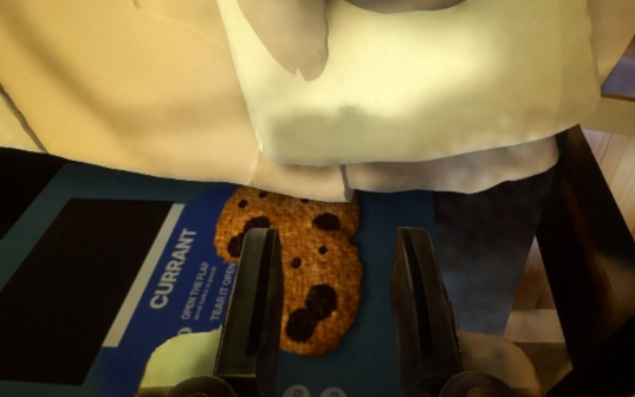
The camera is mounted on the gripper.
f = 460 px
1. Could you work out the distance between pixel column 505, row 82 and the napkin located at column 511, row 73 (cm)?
Somewhere around 0.3 cm.
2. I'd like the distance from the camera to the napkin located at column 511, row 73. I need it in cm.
Roughly 14.6 cm from the viewpoint.
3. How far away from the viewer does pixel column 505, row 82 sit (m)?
0.147 m from the camera.
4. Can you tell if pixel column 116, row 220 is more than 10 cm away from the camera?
yep
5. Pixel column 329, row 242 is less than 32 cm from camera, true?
yep
